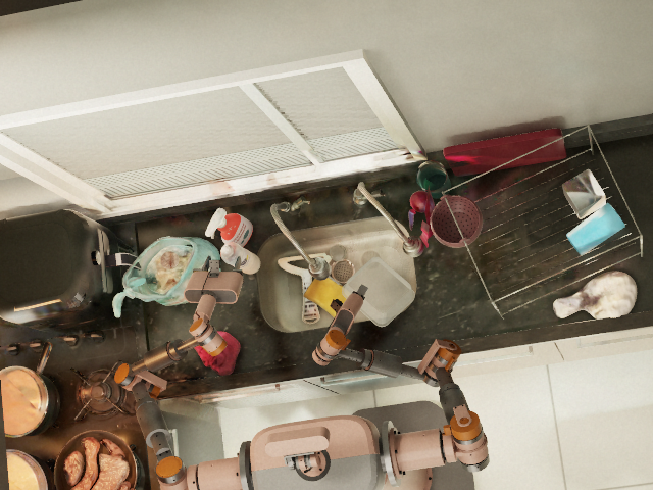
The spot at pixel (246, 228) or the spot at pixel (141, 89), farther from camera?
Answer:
The spot at pixel (246, 228)
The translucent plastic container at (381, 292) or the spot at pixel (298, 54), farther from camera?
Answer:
The translucent plastic container at (381, 292)
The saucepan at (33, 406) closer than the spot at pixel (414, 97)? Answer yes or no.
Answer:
No
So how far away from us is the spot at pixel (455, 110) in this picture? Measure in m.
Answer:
3.94 m
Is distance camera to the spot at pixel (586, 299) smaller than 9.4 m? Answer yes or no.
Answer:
Yes
